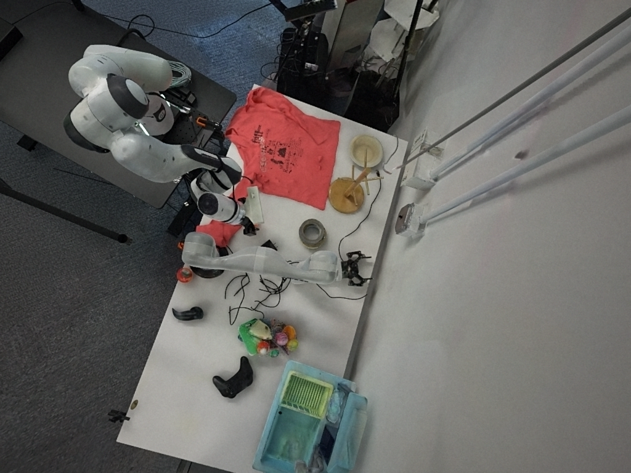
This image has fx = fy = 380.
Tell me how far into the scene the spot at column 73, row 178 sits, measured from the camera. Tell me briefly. 7.3 feet or so.
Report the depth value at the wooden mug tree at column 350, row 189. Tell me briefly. Maybe 5.1 feet.
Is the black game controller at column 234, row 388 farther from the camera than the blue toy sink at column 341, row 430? yes
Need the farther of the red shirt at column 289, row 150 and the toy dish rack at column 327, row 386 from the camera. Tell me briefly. The red shirt, by depth.
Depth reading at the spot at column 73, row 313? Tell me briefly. Somewhere near 6.9 feet.
